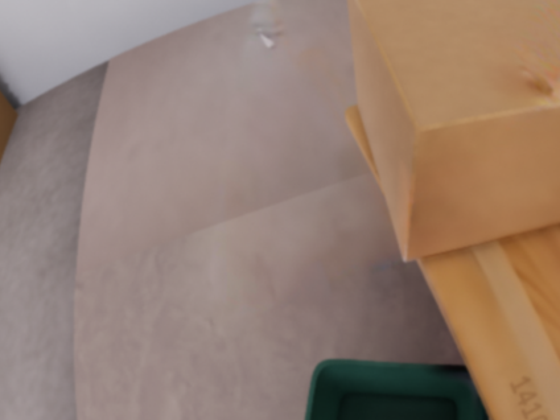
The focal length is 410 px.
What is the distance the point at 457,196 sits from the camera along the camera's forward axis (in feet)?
1.27

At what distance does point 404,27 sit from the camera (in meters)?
0.39

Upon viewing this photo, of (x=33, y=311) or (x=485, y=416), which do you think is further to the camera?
(x=33, y=311)

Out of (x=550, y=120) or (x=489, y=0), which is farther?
(x=489, y=0)

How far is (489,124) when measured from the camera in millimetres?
297

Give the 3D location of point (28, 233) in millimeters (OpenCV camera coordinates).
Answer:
(-1114, 98, 1575)

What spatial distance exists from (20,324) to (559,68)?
5.567 feet

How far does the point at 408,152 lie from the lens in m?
0.34

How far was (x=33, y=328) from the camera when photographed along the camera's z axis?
1.28m

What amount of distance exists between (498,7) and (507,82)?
0.490ft

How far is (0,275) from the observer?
1479mm

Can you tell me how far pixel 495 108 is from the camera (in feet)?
0.96

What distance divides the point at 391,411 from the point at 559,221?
2.012 feet

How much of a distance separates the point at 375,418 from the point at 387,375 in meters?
0.19

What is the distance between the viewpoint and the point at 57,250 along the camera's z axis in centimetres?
146.3

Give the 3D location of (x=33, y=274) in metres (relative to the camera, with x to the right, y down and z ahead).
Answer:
(-0.992, 0.249, 1.427)

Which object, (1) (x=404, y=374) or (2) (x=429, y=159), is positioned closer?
(2) (x=429, y=159)
